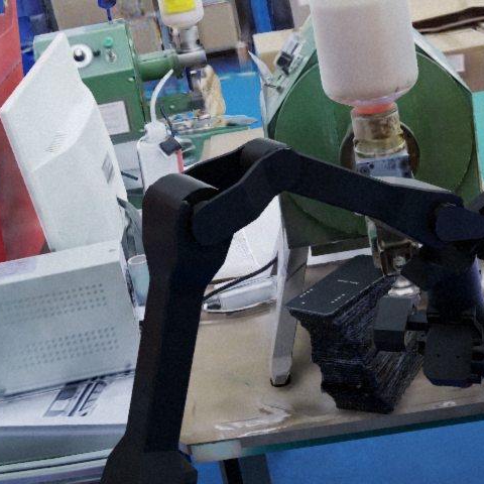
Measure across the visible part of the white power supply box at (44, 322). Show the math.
Physical size ≈ 17.1 cm
Edges: (31, 256), (58, 388)
Size in pixels = √((58 - 31)² + (388 - 256)²) = 135 px
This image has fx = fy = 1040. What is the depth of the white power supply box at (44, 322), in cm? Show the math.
Distance from the camera = focal length × physical size / size in pixels = 1040 × 17.1 / 135 = 131.7 cm
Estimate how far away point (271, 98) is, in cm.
135.4
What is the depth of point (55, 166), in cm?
134.4
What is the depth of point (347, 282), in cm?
121.6
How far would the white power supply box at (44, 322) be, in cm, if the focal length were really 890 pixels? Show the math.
Distance from the camera = focal length × physical size / size in pixels = 890 × 17.1 / 135 = 112.7 cm
